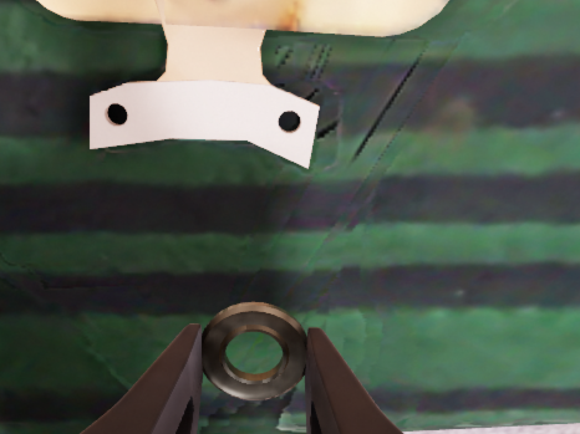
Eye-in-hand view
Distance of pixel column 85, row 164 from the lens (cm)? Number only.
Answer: 15.5
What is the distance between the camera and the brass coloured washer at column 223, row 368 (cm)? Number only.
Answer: 10.8
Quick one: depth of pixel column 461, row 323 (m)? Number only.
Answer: 0.184
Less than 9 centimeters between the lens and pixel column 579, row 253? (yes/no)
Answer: No
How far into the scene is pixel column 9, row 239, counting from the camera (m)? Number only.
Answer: 0.165
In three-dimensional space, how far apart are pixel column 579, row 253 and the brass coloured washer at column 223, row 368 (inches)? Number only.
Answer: 5.4
